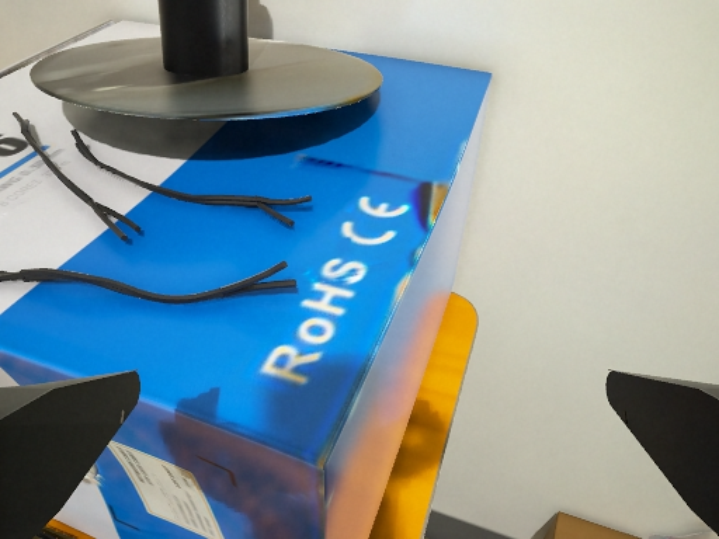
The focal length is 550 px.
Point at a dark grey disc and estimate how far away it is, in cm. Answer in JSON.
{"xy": [165, 68], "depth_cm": 37.3}
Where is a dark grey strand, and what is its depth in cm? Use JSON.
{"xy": [131, 223], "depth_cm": 28.9}
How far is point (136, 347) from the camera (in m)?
0.236
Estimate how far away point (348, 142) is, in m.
0.370
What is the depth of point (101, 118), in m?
0.391
